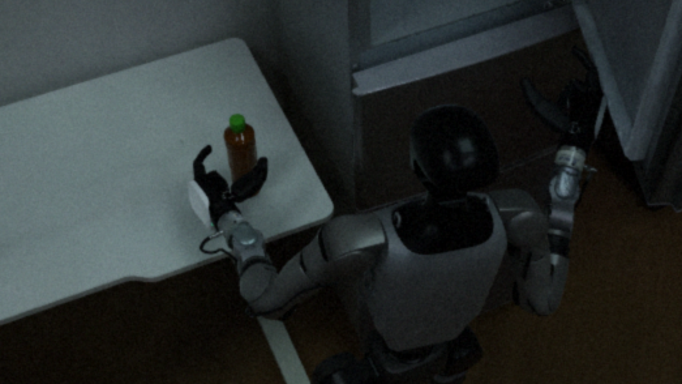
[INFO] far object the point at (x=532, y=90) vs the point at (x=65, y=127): the point at (x=65, y=127)
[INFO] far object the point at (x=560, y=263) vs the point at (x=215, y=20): the point at (x=215, y=20)
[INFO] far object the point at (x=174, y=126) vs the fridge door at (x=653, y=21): the point at (x=174, y=126)
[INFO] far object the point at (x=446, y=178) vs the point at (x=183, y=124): the point at (x=183, y=124)
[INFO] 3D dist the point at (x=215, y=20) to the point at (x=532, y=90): 0.9 m
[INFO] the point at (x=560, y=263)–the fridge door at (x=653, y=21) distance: 0.4 m
